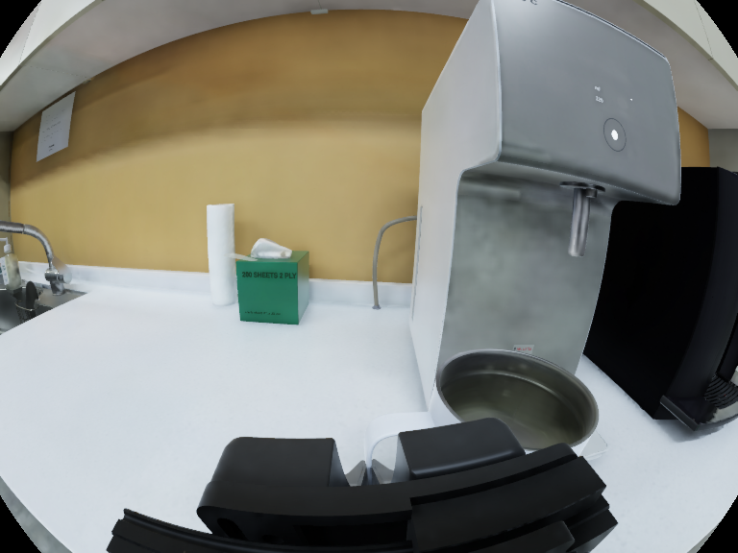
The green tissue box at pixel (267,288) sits sixteen inches from the gripper's fingertips.
